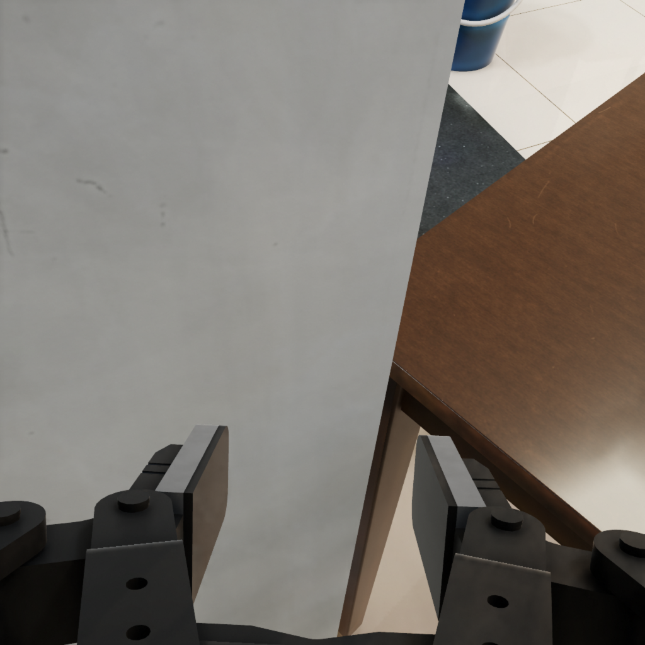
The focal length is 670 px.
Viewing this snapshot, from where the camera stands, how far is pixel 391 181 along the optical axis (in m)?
0.25

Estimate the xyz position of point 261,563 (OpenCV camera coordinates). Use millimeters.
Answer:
(-45, 177, 495)

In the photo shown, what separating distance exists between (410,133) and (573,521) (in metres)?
0.24

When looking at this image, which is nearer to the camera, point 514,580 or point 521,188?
point 514,580

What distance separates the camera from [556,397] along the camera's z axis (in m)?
0.41

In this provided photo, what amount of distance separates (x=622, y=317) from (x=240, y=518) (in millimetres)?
281

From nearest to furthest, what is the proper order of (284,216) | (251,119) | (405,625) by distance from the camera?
(251,119) → (284,216) → (405,625)

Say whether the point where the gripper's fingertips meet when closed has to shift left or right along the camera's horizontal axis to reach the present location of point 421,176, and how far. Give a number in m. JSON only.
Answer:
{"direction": "right", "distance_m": 0.039}

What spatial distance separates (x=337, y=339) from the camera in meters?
0.32

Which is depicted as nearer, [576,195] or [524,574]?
[524,574]

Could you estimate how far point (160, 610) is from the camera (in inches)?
2.92

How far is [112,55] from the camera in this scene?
17.3cm

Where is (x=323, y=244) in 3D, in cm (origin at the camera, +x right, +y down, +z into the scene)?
(0.0, -3.0, 26.4)

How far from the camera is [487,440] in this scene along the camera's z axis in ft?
1.27

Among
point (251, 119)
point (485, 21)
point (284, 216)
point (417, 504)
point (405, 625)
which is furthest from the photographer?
point (485, 21)

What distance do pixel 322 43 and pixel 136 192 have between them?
0.234 ft

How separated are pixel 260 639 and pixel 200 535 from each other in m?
0.05

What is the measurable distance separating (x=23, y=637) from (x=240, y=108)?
0.496ft

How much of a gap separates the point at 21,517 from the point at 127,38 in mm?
123

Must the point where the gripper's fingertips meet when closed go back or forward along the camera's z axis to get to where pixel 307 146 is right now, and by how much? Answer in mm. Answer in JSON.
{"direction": "forward", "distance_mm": 75}

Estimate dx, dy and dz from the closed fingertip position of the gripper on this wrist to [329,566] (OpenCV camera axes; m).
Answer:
(0.007, 0.173, 0.425)

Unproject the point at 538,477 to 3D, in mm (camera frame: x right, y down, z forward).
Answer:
(119, 85, 372)

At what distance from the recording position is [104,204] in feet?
0.67

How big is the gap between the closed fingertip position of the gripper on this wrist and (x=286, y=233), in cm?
12.2

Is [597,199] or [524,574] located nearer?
[524,574]

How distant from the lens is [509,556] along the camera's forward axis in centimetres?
9.8

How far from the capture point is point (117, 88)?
0.591ft
